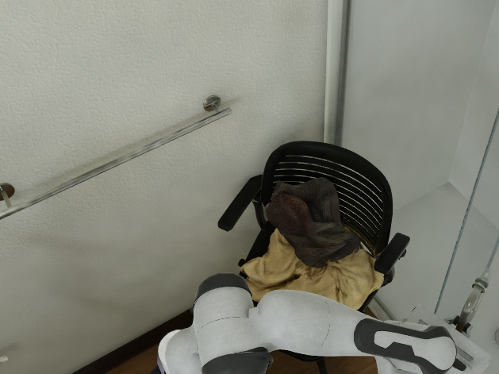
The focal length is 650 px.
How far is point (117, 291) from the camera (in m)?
2.220
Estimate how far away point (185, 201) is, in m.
2.102
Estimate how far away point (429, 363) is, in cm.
123.2
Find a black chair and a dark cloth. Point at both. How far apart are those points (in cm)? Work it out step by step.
Black chair: at (385, 252), depth ≈ 194.3 cm
Dark cloth: at (303, 211), depth ≈ 205.4 cm
Gap in the image plane ≈ 27.3 cm
Depth gap = 205.4 − 194.3 = 11.1 cm
Straight-line distance = √(gap in the image plane² + depth gap²) = √(27.3² + 11.1²) = 29.5 cm
